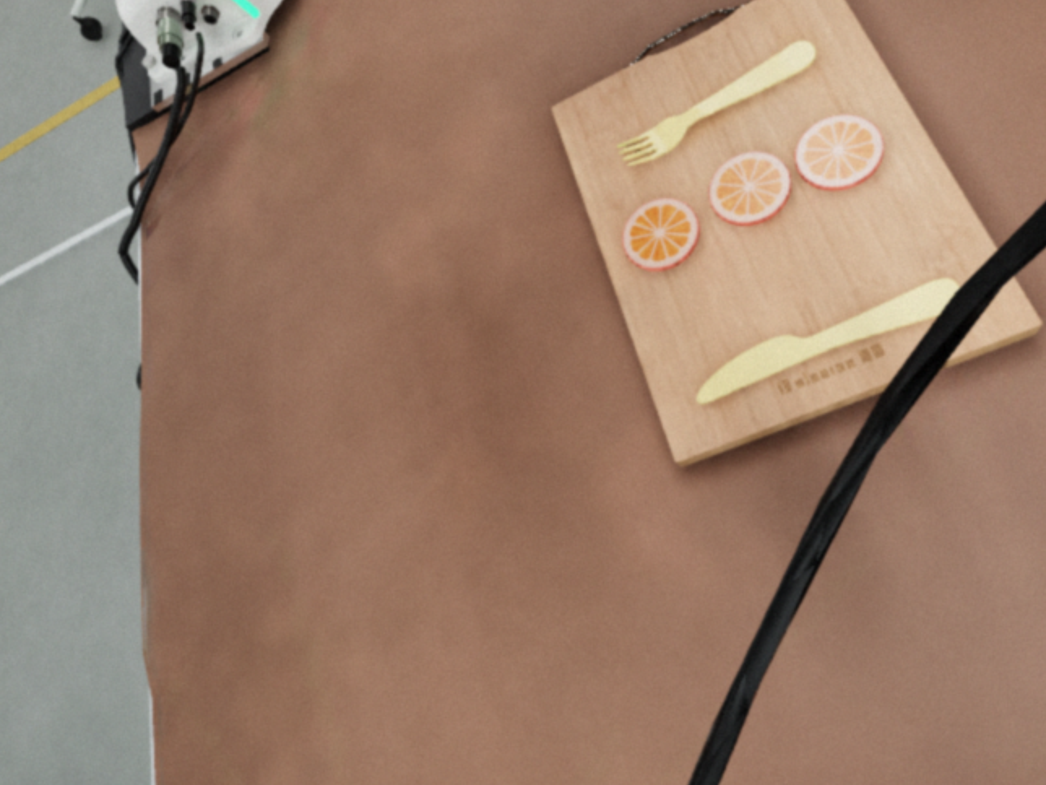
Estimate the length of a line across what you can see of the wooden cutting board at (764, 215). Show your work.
Real span ≈ 23.5 cm
Opposite edges: (612, 281), (933, 143)
Span in pixels = √((933 − 612)² + (281 − 143)²) = 349 px
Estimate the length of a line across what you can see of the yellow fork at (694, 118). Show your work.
Real span ≈ 16.0 cm
Opposite edges: (622, 160), (815, 48)
Span in pixels = √((815 − 622)² + (160 − 48)²) = 223 px
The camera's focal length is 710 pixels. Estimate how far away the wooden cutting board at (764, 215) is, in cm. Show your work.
Depth = focal length × real span ÷ span in pixels = 710 × 23.5 ÷ 349 = 47.8 cm
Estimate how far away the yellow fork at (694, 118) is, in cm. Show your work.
Depth = focal length × real span ÷ span in pixels = 710 × 16.0 ÷ 223 = 50.9 cm
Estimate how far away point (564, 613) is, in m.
0.49
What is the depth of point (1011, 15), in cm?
50.0
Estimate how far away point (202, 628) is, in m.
0.60
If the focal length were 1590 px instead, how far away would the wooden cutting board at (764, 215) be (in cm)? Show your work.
Depth = focal length × real span ÷ span in pixels = 1590 × 23.5 ÷ 349 = 107.1 cm
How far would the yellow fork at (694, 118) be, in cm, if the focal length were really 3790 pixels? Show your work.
Depth = focal length × real span ÷ span in pixels = 3790 × 16.0 ÷ 223 = 271.9 cm
